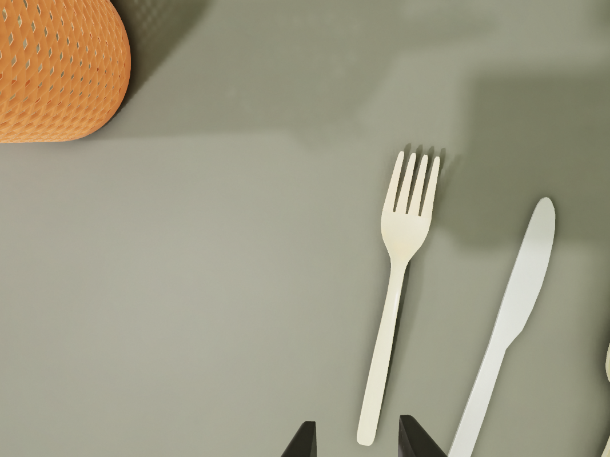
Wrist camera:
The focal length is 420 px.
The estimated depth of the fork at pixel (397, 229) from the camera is 210 millimetres.
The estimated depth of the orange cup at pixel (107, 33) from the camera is 190 millimetres.
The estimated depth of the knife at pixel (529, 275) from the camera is 205 millimetres.
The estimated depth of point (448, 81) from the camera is 197 millimetres.
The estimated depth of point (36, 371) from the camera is 249 millimetres.
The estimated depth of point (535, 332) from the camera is 212 millimetres.
